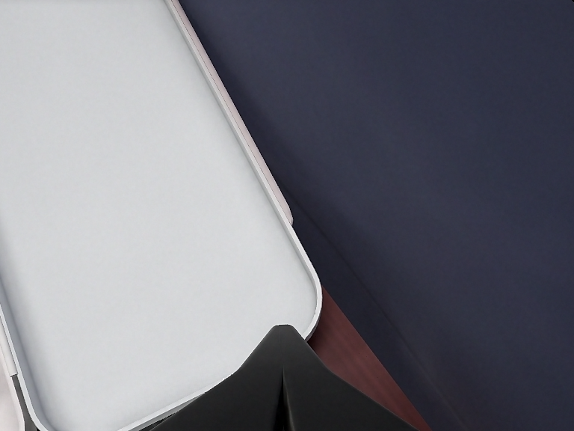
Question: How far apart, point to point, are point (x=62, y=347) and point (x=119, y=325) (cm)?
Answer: About 1.8 centimeters

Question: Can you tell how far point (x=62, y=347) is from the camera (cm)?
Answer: About 18.5 centimeters

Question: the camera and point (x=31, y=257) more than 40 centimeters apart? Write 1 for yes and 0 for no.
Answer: 0

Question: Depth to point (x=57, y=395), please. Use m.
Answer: About 0.179 meters

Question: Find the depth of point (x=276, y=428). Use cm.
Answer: About 7.7 centimeters

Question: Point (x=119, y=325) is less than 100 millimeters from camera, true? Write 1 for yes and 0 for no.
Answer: 0

